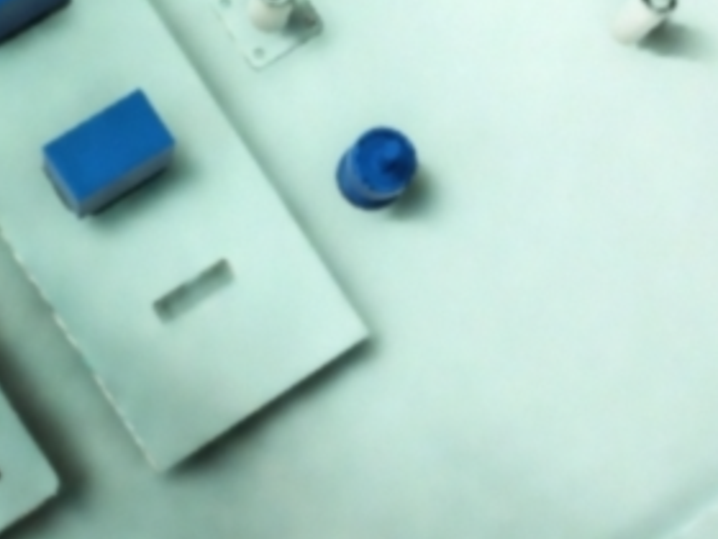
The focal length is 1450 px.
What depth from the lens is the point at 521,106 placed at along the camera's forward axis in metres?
0.30

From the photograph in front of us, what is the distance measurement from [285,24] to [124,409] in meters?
0.09

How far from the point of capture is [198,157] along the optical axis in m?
0.28

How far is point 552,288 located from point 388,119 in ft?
0.16

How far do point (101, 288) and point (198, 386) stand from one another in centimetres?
2.6

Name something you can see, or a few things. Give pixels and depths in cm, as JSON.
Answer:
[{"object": "blue short cylinder", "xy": [378, 162], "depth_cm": 28.1}]

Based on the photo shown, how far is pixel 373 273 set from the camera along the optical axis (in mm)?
293

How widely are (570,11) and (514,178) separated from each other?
0.04 metres

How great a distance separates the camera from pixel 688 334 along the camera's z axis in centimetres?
30.3

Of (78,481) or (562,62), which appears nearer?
(78,481)

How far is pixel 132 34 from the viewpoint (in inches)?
11.15

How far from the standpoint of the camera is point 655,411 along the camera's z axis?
0.980ft

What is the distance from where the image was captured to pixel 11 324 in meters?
0.28

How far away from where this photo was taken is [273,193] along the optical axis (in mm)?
283

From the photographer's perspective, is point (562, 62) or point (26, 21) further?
point (562, 62)

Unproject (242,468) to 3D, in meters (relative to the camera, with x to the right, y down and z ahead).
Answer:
(-0.023, 0.039, 0.282)

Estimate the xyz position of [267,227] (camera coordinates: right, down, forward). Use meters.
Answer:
(-0.018, -0.008, 0.282)

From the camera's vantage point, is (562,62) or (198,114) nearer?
(198,114)
